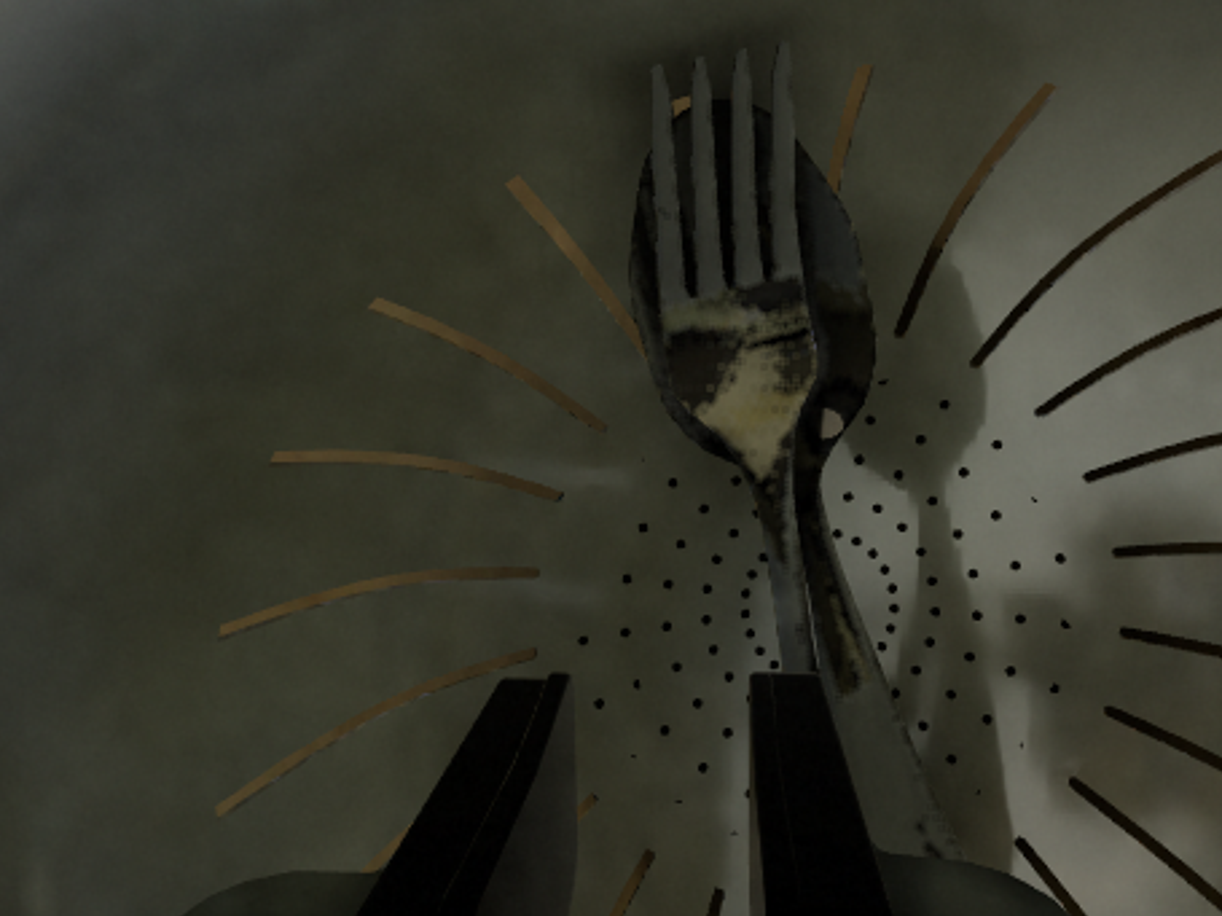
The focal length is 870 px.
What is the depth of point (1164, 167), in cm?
14.2
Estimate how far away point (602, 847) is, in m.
0.20
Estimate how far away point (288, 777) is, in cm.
15.2
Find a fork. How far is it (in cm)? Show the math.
Location: (758, 396)
Endpoints: (666, 369), (815, 356)
Span in pixels = √((815 - 666)² + (369 - 356)²) = 150 px
Actual span ≈ 2.7 cm
Depth = focal length × actual span / span in pixels = 870 × 2.7 / 150 = 15.7 cm
